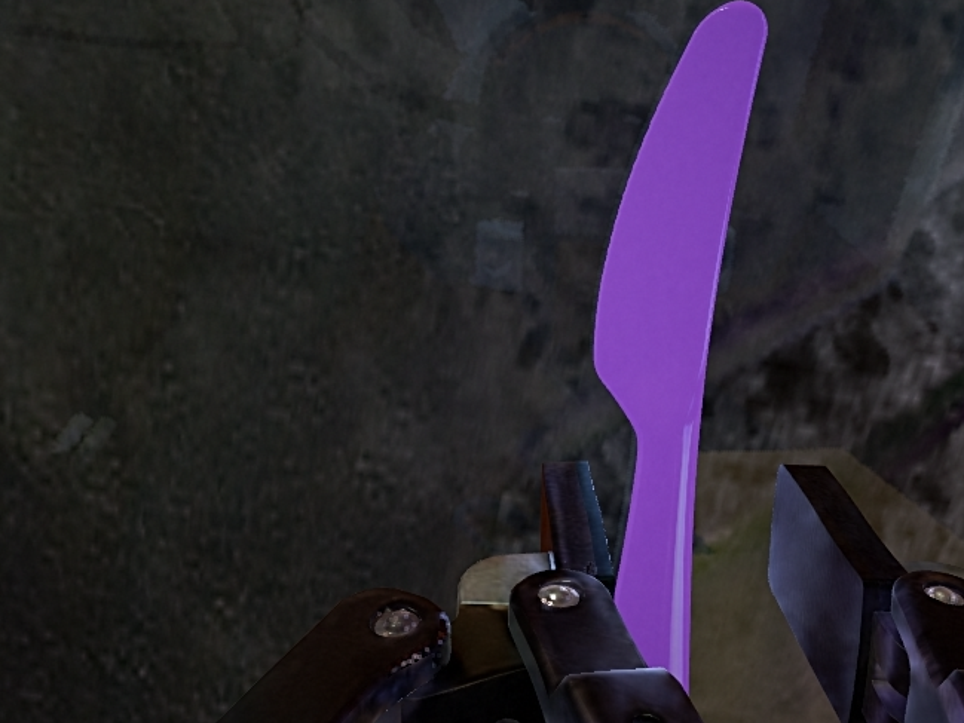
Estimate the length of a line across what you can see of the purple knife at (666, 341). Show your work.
Actual size ~ 2.2 cm
Edge pixels: (594, 333), (708, 347)
Size in the image = sqrt((708 - 594)**2 + (347 - 333)**2) = 115 px
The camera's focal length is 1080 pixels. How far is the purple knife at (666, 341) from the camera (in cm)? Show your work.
Distance = focal length * actual size / size in the image = 1080 * 2.2 / 115 = 20.7 cm
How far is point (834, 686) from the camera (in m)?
0.141
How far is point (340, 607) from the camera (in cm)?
11.8
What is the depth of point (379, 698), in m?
0.107
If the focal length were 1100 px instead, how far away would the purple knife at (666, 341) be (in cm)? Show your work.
Distance = focal length * actual size / size in the image = 1100 * 2.2 / 115 = 21.0 cm
